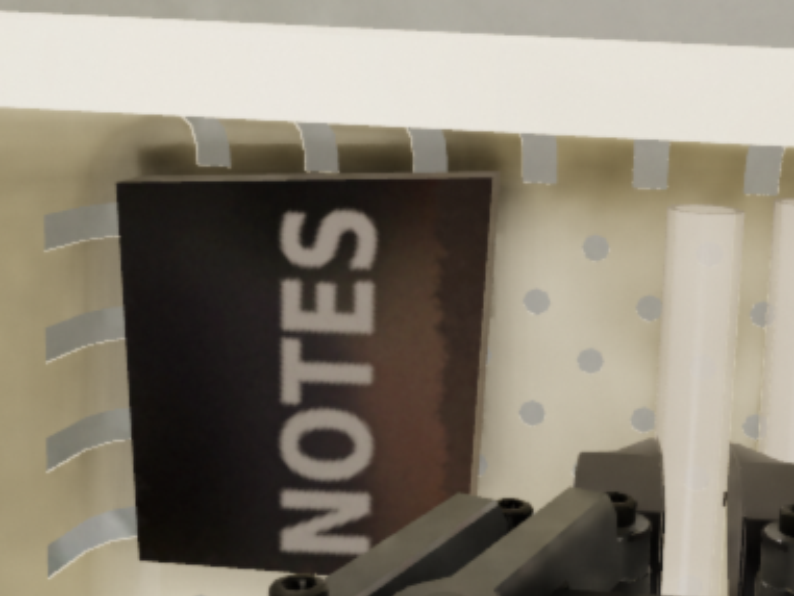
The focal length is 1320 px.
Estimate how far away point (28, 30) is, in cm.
17.3
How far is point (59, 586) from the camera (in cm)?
24.8
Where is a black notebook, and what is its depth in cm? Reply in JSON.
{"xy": [296, 440], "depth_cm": 24.7}
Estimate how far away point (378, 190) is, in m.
0.240
